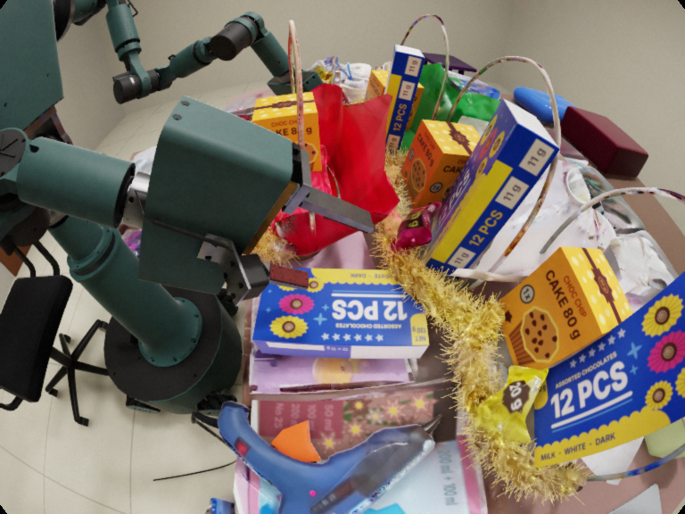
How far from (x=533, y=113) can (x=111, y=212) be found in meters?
1.154

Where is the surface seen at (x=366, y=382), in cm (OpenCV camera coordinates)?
(2.6, 13.6, 29.7)

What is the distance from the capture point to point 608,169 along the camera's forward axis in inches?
22.58

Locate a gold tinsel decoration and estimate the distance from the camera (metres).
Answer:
(570, 476), 0.149 metres

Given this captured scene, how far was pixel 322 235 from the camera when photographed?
1.078ft

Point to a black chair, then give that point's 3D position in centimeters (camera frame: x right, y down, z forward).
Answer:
(37, 326), at (-103.1, 23.3, 57.1)

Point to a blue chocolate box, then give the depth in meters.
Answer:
[338,324], 0.296 meters

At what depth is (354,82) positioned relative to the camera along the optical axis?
625 mm

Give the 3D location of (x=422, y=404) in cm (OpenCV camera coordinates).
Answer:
(8.6, 15.9, 27.8)

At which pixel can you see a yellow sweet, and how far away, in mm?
(517, 401), 204 mm

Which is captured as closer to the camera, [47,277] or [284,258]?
[284,258]

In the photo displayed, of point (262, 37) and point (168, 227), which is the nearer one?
point (168, 227)

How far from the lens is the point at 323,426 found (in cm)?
26.6

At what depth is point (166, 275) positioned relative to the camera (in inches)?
7.94

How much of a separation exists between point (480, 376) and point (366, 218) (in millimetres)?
181

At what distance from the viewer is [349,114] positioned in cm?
38.9

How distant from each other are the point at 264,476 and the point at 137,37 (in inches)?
32.30

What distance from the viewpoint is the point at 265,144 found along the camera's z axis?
149 mm

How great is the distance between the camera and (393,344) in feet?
0.924

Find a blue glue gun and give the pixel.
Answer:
[353,468]

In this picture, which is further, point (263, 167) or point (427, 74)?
point (427, 74)

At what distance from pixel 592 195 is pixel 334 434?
0.657 meters
